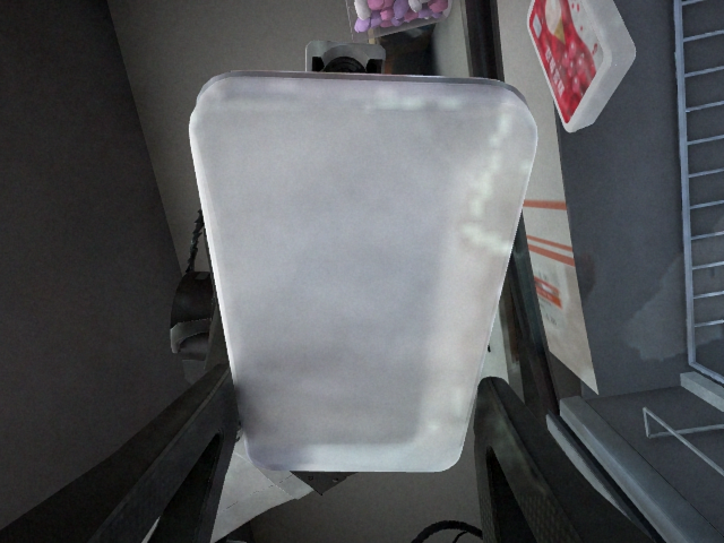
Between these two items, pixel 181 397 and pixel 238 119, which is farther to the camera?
pixel 181 397

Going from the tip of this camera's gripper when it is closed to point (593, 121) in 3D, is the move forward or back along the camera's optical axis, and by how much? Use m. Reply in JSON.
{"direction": "forward", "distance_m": 0.139}

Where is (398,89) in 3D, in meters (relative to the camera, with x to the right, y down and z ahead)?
(0.006, -0.029, 0.065)

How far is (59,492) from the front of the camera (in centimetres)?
5.8

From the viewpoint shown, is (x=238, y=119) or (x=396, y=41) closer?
(x=238, y=119)

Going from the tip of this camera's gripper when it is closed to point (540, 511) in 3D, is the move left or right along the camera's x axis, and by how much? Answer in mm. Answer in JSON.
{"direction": "right", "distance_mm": 29}

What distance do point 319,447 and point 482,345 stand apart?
4.9 cm

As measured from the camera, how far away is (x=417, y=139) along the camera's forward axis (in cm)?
6.4

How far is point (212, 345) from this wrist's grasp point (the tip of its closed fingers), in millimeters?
55

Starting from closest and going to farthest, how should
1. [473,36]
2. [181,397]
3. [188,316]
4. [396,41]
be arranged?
[181,397], [188,316], [473,36], [396,41]

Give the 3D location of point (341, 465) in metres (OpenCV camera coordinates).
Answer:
(-0.005, 0.051, 0.106)

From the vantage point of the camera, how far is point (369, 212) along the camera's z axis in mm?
70

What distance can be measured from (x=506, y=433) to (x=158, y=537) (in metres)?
0.07

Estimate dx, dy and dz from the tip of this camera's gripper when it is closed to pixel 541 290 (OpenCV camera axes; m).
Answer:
(0.179, -0.010, 0.300)

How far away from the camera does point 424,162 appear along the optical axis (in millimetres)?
65

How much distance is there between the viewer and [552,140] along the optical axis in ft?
1.00

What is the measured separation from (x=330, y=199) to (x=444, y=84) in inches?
1.08

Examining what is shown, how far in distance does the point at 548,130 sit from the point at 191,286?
279mm

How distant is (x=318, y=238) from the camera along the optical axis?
7.2cm

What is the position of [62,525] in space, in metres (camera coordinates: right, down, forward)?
(-0.039, 0.033, 0.053)

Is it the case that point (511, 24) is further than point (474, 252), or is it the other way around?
point (511, 24)

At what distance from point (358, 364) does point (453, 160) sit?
0.154 feet

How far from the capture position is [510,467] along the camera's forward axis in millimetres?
76

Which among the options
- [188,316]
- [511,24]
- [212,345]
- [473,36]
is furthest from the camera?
[473,36]

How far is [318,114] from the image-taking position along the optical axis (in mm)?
62

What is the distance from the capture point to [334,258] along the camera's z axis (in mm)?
74
